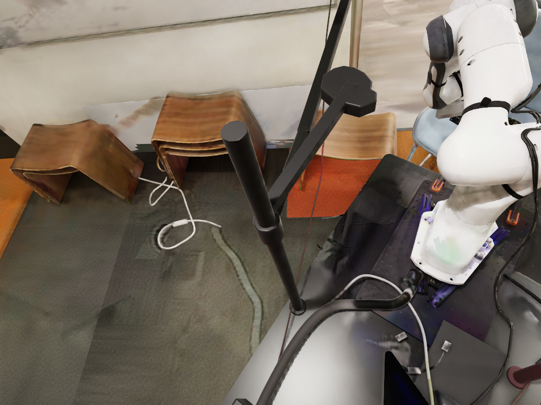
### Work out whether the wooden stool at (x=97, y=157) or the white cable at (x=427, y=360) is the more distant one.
wooden stool

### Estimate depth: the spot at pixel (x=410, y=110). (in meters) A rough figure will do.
2.2

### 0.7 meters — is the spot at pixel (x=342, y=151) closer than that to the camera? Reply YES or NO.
NO

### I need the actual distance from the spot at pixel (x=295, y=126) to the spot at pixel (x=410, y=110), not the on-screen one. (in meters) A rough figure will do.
0.8

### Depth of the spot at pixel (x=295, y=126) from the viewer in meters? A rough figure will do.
2.1

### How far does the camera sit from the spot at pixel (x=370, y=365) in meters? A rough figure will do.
0.8

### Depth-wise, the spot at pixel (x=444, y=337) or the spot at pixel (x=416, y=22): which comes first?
spot at pixel (x=444, y=337)

